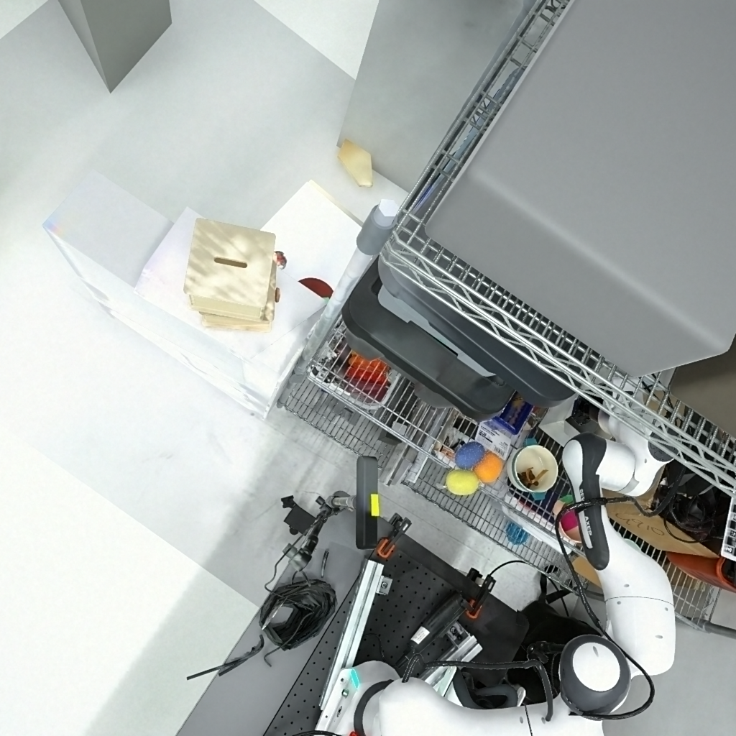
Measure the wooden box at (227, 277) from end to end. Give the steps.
Real size: about 20.1 cm
Endpoints: (221, 315), (237, 225)
Size in the image = sqrt((237 - 221)^2 + (315 - 225)^2) = 91 px
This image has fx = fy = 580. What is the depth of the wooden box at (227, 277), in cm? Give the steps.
Depth = focal length * real size / size in the image = 580 * 20.1 / 91 = 128.1 cm
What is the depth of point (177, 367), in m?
2.151
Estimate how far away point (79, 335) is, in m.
2.097
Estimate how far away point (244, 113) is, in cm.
242.7
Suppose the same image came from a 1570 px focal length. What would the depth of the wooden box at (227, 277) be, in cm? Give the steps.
Depth = focal length * real size / size in the image = 1570 * 20.1 / 91 = 346.8 cm
